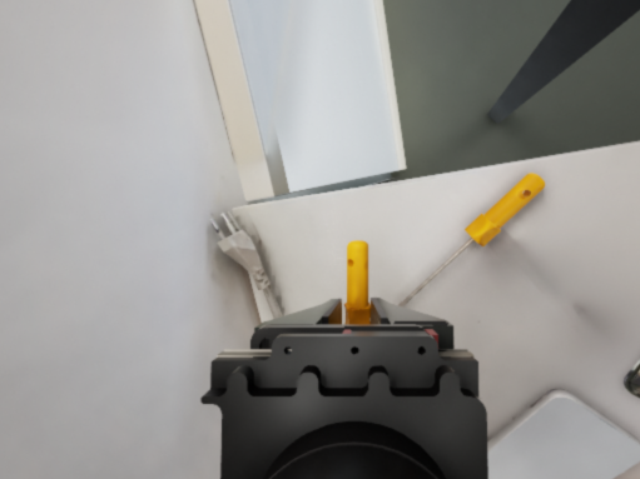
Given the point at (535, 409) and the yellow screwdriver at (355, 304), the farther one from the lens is the point at (535, 409).
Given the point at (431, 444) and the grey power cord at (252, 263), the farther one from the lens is the grey power cord at (252, 263).
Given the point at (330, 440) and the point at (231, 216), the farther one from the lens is the point at (231, 216).
